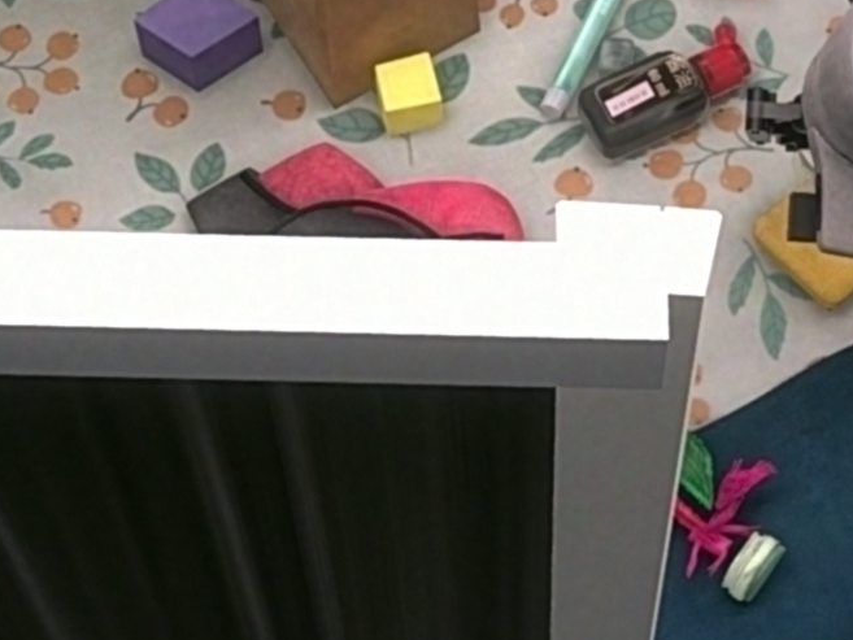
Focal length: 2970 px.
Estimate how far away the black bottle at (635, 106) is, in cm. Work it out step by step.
Actual size: about 8.2 cm
Edge pixels: (585, 129), (703, 76)
Apparent size = sqrt((703 - 585)^2 + (129 - 76)^2) = 129 px
Distance from the camera = focal length * actual size / apparent size = 2970 * 8.2 / 129 = 188.8 cm
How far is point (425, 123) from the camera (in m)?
1.892
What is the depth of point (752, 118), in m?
1.679
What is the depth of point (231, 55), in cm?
189.8
